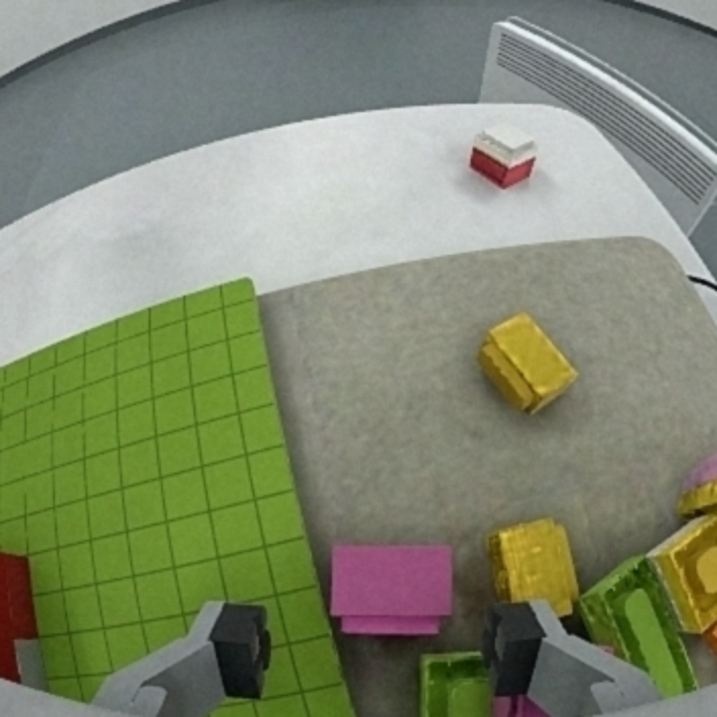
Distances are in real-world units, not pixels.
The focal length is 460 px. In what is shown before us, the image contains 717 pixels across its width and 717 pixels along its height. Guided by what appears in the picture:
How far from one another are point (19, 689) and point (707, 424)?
0.242m

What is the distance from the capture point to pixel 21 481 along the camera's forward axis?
0.479 ft

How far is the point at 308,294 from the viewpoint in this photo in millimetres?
193

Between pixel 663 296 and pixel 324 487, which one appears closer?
pixel 324 487

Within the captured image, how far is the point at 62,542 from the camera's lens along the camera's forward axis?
0.134m

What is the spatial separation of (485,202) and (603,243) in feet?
0.319

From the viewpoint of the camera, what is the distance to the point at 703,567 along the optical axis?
11.0 cm

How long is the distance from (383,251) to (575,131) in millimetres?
238

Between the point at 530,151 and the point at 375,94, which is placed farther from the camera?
the point at 375,94

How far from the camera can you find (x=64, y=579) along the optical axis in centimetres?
12.7

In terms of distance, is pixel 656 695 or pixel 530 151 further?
pixel 530 151

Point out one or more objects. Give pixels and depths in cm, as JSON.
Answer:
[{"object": "pink toy brick", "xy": [369, 575], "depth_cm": 10.8}, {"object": "yellow toy brick", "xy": [520, 341], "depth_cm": 16.0}]

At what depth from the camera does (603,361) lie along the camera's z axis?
174 mm

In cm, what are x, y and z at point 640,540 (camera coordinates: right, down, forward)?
(10.6, 6.3, 13.7)

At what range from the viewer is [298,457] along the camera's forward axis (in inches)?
6.20

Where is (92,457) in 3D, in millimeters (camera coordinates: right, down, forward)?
(-101, 33, 150)

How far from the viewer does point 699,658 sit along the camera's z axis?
111 mm

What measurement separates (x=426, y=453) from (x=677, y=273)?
0.173 m
